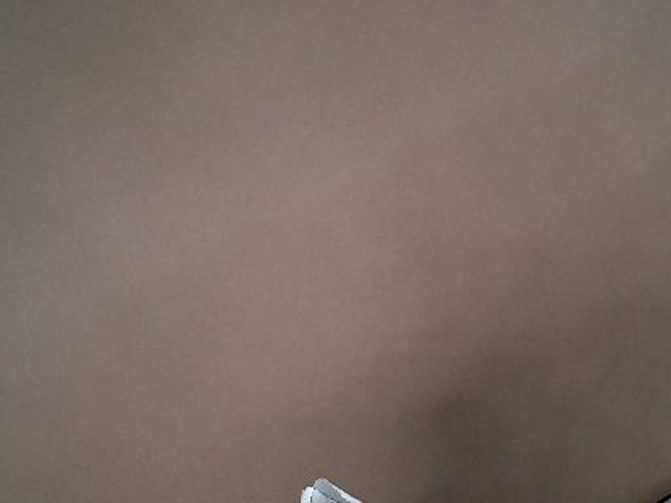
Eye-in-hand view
[request] what is distance of the surface at (589, 481) to the camera
In millimeters, please. Return JSON.
[reply] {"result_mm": 299}
[request] what is distance of the surface at (112, 363) to the camera
In millimeters, please. Return JSON.
[reply] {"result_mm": 283}
[request] what is distance of the surface at (481, 489) to the camera
In millimeters, please. Return JSON.
[reply] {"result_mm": 294}
[request] what is distance of the surface at (631, 71) to the camera
In millimeters, please. Return JSON.
[reply] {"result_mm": 314}
